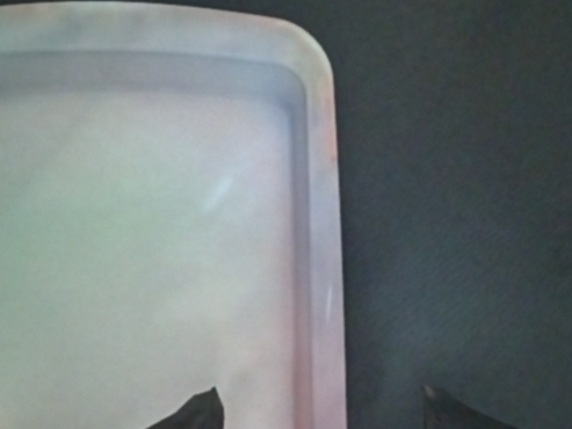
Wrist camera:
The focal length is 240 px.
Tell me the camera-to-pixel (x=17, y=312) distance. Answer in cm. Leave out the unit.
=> 7.7
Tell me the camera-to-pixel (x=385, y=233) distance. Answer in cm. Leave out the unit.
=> 7.9
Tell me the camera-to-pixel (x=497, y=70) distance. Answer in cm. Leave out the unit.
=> 8.5
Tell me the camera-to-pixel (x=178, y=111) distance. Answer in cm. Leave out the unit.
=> 8.4
